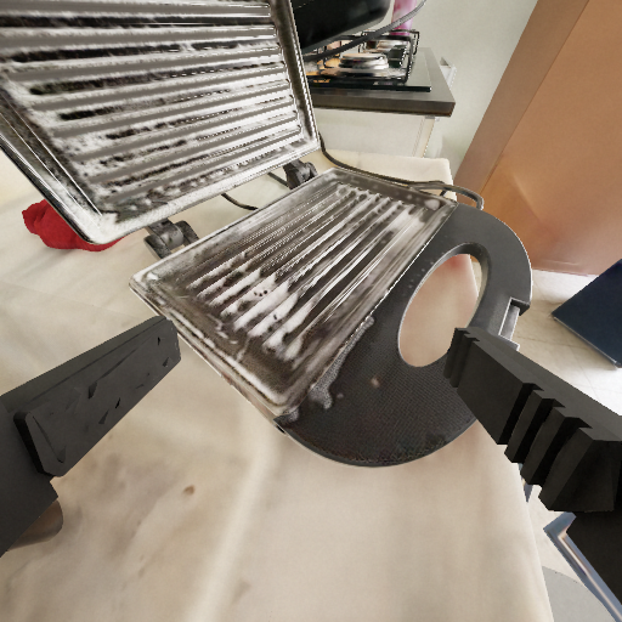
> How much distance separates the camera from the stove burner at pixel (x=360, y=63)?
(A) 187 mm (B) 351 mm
(B) 351 mm
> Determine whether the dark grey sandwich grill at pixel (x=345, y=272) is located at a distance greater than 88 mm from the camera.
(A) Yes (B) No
(A) Yes
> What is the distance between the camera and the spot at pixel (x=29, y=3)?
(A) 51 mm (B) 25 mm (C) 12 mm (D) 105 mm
(D) 105 mm
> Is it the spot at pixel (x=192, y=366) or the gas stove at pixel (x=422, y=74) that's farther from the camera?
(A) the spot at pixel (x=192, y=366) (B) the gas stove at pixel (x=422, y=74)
(B) the gas stove at pixel (x=422, y=74)
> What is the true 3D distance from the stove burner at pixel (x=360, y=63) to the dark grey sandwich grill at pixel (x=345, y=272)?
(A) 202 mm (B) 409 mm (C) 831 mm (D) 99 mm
(B) 409 mm
